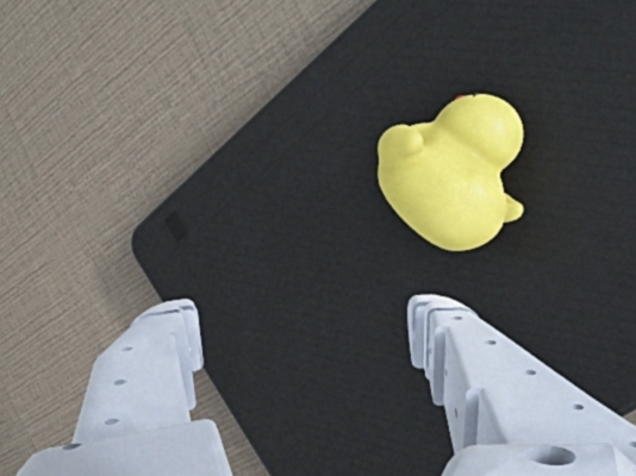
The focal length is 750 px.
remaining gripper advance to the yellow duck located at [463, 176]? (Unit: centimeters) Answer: 1.6 centimeters
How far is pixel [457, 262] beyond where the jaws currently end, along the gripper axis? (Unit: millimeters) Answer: 39 millimeters
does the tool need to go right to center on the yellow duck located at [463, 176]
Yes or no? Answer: Yes
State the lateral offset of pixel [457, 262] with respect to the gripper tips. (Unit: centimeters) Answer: 2.8 centimeters to the right
